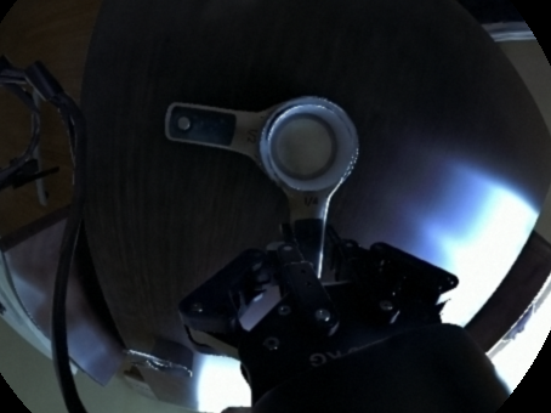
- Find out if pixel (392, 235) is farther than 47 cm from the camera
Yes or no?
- No
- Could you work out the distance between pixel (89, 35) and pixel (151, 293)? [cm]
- 130.8 cm
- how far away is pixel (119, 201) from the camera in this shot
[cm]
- 19.2 cm
